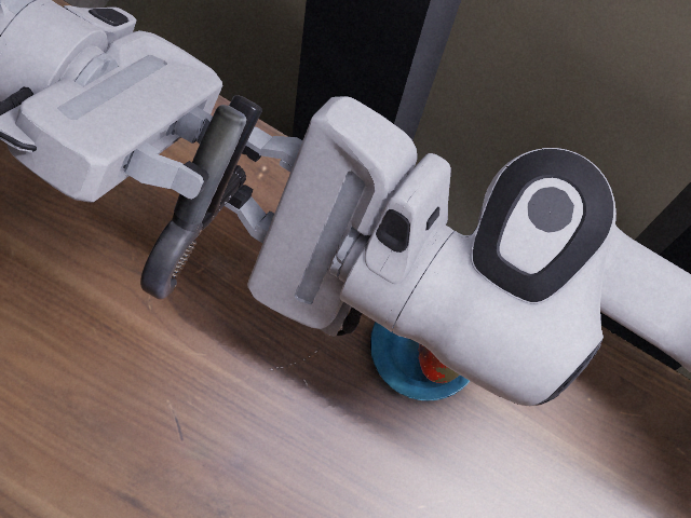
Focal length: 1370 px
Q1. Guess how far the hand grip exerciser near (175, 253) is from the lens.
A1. 948 mm

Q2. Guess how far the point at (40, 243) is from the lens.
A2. 1218 mm

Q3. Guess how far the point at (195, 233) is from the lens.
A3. 962 mm

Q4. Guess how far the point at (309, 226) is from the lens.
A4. 1005 mm

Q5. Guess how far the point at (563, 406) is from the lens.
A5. 1213 mm

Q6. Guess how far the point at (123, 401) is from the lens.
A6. 1184 mm

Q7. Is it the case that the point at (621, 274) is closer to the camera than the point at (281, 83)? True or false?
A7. true

